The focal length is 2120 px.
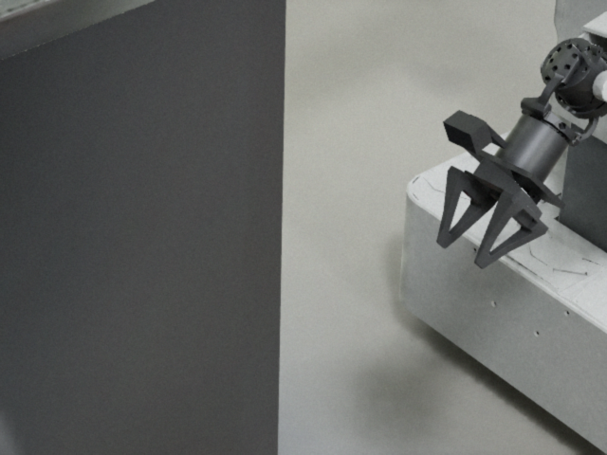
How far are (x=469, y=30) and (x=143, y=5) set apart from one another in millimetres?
2112

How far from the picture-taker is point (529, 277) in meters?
2.759

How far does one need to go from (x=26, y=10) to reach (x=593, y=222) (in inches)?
53.33

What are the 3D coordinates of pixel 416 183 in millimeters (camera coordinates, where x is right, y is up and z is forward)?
(156, 61, 2925)

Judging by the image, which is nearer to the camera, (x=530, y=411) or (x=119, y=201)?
(x=119, y=201)

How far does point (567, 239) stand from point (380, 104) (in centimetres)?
77.6

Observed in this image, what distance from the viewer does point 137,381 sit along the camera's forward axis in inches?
74.82

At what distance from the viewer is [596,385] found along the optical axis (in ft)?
8.956

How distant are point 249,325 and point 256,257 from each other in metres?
0.077

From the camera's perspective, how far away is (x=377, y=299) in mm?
3120

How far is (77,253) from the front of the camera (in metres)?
1.768

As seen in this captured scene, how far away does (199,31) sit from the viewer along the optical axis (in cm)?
173.9

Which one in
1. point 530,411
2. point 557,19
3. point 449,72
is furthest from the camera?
point 449,72

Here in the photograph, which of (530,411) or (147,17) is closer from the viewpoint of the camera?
(147,17)

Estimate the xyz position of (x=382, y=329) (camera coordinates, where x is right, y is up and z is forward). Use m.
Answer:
(0.115, -0.147, 3.063)

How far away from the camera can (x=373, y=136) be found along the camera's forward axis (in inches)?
136.49

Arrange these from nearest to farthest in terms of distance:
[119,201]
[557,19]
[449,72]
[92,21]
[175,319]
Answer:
[92,21]
[119,201]
[175,319]
[557,19]
[449,72]

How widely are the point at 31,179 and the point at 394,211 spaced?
164.5 cm

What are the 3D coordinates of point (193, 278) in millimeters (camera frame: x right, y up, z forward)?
(-98, -45, 1883)

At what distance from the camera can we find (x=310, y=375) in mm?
2975

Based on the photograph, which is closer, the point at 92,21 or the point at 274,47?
the point at 92,21

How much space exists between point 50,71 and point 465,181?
24.31 inches

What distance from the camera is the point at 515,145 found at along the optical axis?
6.960 feet
